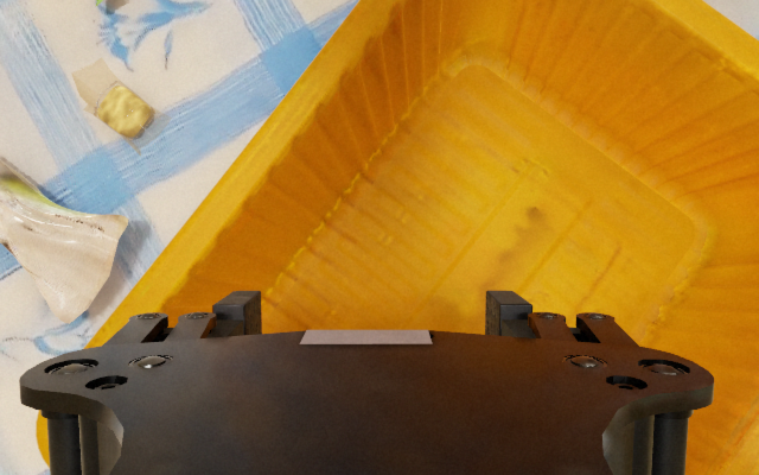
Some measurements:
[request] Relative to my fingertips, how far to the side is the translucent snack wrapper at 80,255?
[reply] left 12.8 cm
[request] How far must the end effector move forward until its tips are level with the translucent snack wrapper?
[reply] 9.5 cm
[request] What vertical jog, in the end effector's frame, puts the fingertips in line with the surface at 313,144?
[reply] up 5.2 cm
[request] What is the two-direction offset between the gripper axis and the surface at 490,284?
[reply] right 5.4 cm; down 1.0 cm
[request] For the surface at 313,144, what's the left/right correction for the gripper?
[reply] left 2.4 cm
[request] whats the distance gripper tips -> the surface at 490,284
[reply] 12.7 cm
